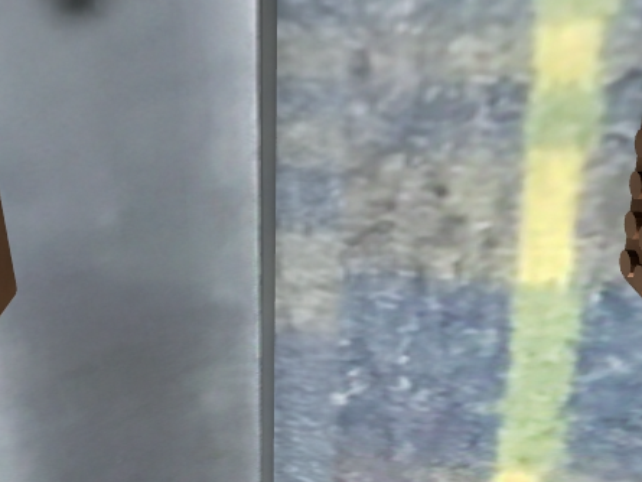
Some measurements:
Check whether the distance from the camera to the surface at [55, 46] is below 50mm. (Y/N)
N
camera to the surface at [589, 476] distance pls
roughly 236mm
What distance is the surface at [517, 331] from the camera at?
roughly 205mm
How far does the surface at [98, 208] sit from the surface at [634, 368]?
roughly 145mm
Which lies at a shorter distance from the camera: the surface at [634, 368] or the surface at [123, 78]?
the surface at [123, 78]
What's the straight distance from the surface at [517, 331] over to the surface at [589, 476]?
roughly 63mm
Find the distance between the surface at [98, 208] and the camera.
roughly 154mm
